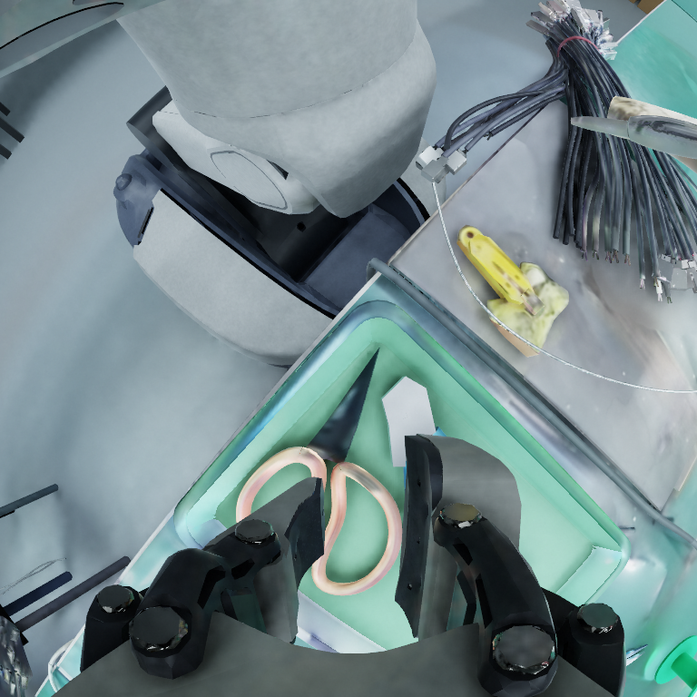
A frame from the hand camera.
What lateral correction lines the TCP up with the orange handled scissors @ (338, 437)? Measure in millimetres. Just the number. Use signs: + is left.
14
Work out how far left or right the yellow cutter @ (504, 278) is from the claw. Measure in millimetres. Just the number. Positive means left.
-70
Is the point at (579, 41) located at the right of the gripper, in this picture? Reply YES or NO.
YES
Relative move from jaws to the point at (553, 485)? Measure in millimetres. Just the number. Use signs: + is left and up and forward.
(-98, -27, 48)
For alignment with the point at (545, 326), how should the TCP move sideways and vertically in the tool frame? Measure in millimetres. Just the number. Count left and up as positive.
(-92, 55)
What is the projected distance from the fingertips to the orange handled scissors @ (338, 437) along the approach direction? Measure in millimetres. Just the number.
59
